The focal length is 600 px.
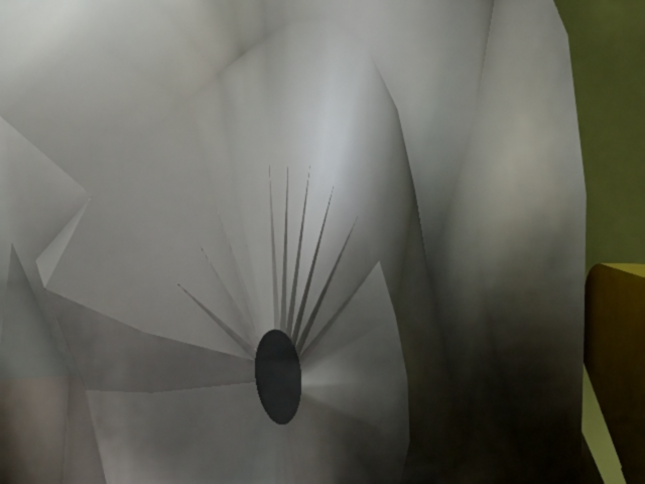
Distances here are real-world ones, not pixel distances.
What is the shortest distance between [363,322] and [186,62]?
0.149 feet

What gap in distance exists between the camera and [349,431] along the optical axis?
6.9cm

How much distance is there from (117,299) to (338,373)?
26mm

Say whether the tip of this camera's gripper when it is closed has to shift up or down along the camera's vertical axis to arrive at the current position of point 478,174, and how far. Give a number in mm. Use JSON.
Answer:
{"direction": "up", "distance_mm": 17}

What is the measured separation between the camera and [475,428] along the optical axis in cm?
7.5

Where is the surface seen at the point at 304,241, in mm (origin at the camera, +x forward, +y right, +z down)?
(72, -2, 0)

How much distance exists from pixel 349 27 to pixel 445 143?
0.020 m

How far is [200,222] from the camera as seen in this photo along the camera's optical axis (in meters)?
0.075

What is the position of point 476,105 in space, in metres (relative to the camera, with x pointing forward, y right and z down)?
(0.081, 0.021, -0.018)

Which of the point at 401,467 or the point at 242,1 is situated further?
the point at 242,1

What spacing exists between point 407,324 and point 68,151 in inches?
1.83

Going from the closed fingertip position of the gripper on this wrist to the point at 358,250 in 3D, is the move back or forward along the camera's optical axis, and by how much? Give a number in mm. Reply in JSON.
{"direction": "back", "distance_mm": 23}

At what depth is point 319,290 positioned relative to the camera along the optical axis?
0.070 metres

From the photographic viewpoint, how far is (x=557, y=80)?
0.080 meters

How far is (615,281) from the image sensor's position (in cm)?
8.3

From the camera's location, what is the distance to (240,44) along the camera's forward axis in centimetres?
8.9

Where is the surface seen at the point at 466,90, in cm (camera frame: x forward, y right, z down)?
(8.0, 1.9, -2.0)

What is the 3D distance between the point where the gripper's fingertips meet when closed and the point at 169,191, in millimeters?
26

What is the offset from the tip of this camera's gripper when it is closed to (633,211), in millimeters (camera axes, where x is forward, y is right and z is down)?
(99, 107, -18)

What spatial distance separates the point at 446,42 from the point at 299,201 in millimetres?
28

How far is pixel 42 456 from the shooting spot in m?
0.083

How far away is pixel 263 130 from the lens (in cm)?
8.1

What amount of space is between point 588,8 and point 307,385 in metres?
0.165
